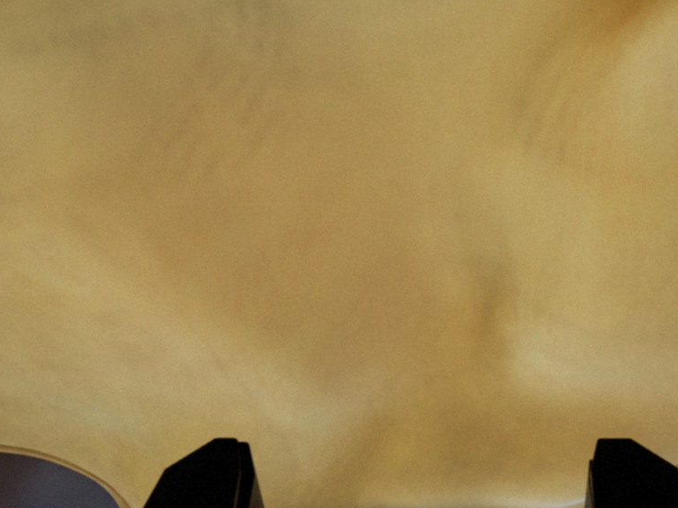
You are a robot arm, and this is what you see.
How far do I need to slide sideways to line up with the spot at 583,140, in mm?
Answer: right: 24 millimeters
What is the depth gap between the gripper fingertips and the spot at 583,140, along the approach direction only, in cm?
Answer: 4.9 centimeters
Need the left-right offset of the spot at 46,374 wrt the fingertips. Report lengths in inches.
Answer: left: 3.2 inches
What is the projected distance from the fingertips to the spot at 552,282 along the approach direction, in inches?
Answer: 2.0 inches
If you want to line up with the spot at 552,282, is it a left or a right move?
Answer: right
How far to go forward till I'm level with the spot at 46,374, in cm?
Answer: 6.3 centimeters
